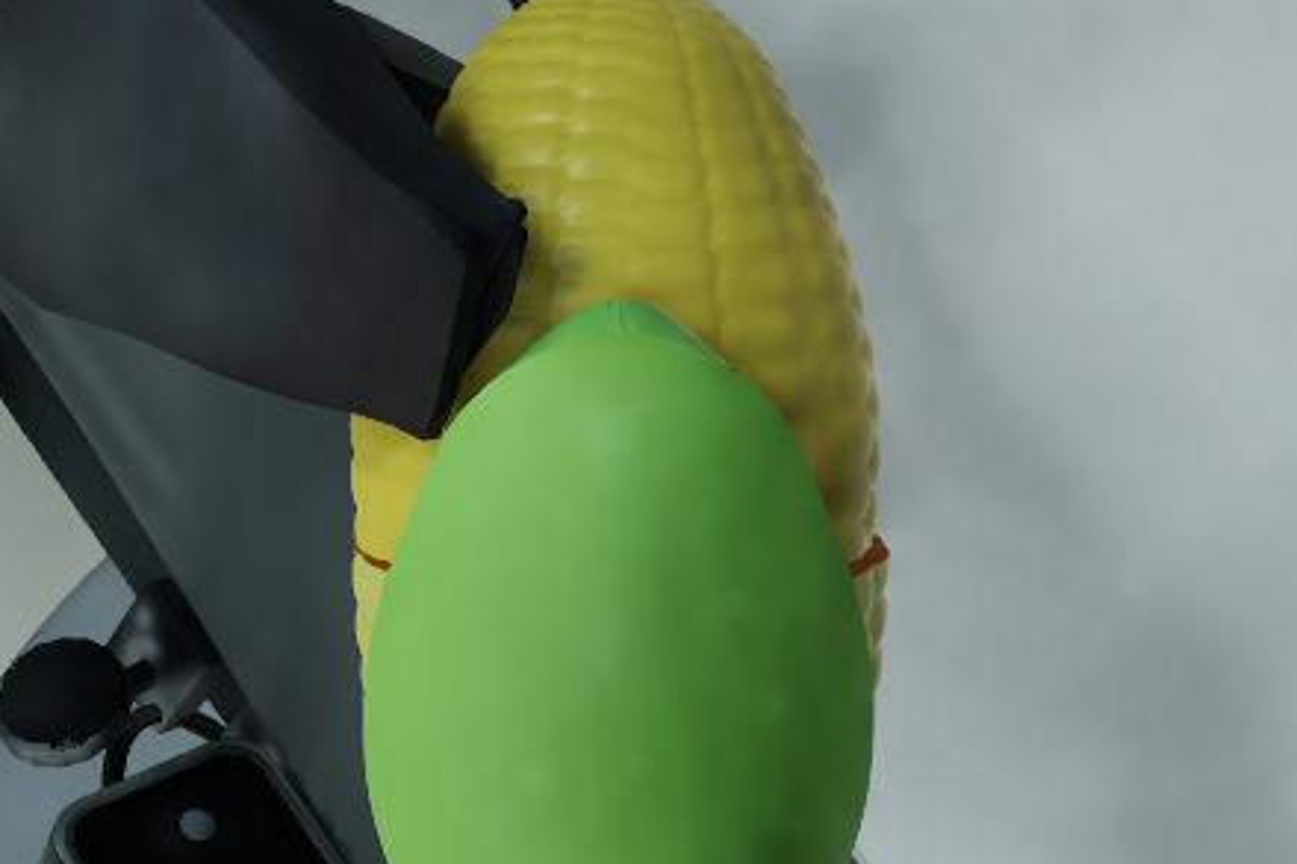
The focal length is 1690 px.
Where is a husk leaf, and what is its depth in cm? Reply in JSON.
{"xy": [552, 664], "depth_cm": 10.3}
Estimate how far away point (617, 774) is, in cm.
10.5
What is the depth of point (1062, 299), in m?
0.212
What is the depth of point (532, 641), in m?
0.103
